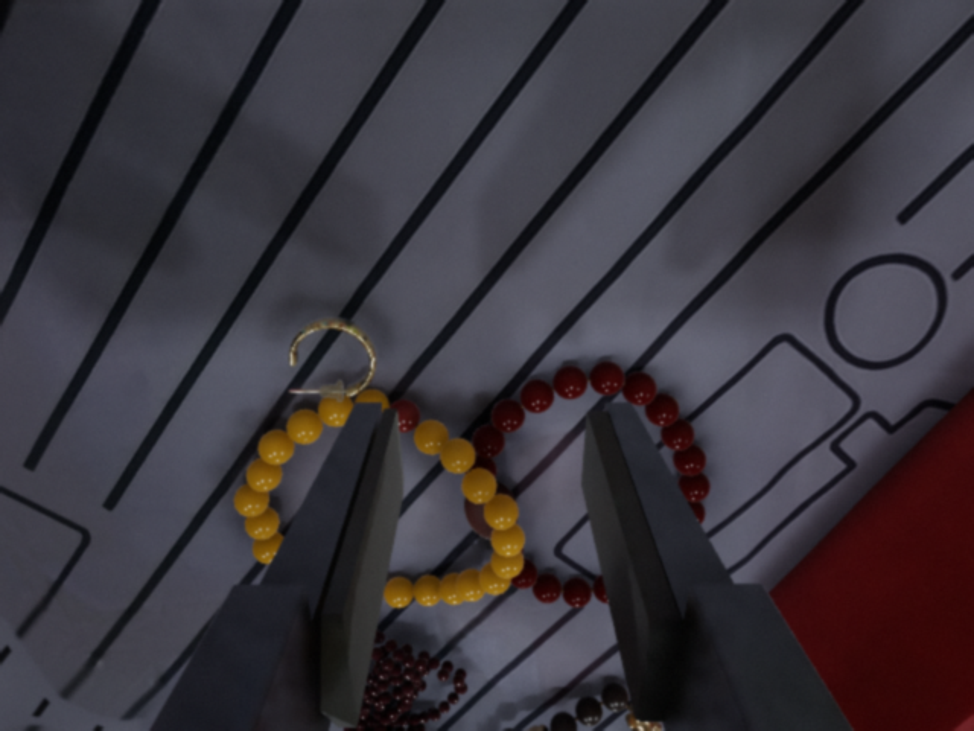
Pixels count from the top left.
[INFO] tip-to-dark red bead strand at (387, 666) offset (inches; positive means left and up and forward): (1, -3, 1)
[INFO] tip-to-pixel (837, 559) offset (inches; count left and up and forward as positive): (-3, -2, 1)
[INFO] Up/down (gripper camera) from the tool axis to the yellow bead bracelet at (506, 527): down
